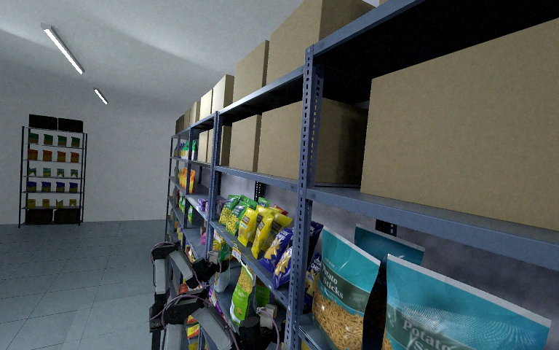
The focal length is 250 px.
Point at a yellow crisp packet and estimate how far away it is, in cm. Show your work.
Pixel: (267, 225)
Edges: (252, 252), (271, 215)
Apparent size = √((271 - 252)² + (252 - 215)²) = 42 px
Physical size ≈ 20.7 cm
Distance = focal length × physical size / apparent size = 250 × 20.7 / 42 = 123.2 cm
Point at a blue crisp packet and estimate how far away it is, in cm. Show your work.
Pixel: (268, 259)
Edges: (264, 267), (292, 228)
Apparent size = √((292 - 264)² + (267 - 228)²) = 48 px
Physical size ≈ 19.7 cm
Distance = focal length × physical size / apparent size = 250 × 19.7 / 48 = 102.6 cm
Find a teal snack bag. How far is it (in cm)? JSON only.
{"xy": [338, 292], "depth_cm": 60.2}
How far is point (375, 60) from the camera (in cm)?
70.4
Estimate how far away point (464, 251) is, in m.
0.73
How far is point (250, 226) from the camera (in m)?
1.28
